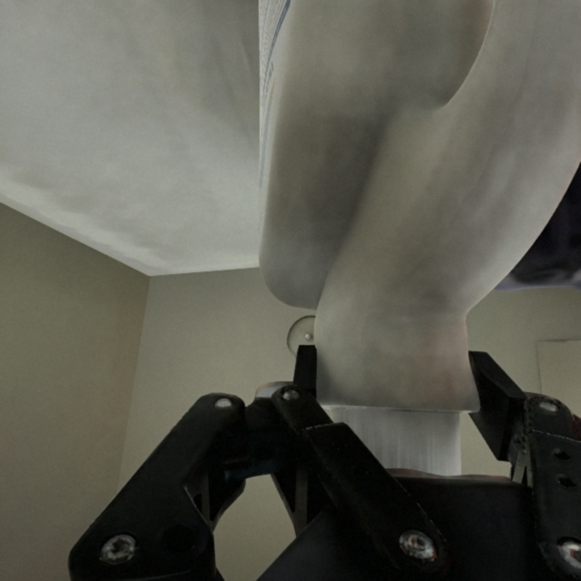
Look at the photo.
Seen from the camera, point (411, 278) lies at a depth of 4.8 inches.
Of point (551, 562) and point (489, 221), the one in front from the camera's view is point (551, 562).
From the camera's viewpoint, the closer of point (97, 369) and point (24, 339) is point (24, 339).
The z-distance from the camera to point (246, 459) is 4.7 inches.
